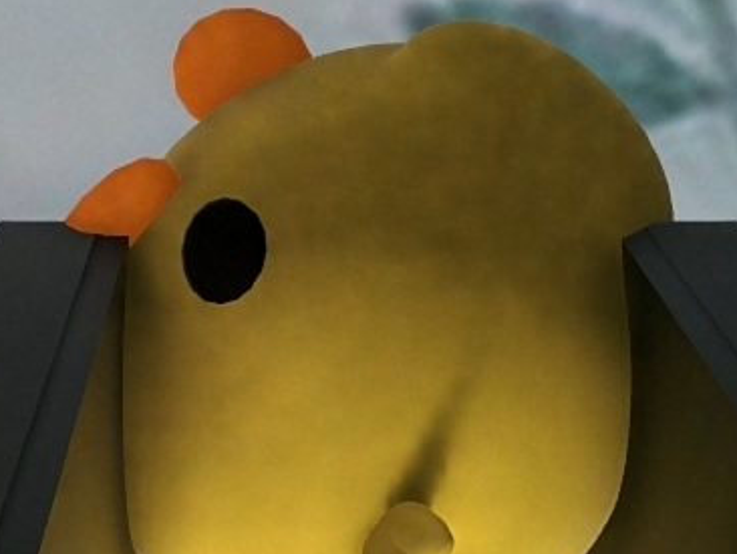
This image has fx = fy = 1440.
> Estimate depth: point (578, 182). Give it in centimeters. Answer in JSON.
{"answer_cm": 6.9}
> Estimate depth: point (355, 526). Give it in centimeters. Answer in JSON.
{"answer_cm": 6.2}
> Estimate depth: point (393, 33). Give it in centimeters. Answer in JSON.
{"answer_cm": 13.7}
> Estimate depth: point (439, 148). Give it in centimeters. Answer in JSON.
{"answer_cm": 6.6}
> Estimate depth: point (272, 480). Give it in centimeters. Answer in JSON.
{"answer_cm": 6.2}
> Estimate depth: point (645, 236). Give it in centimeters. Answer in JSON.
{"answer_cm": 7.0}
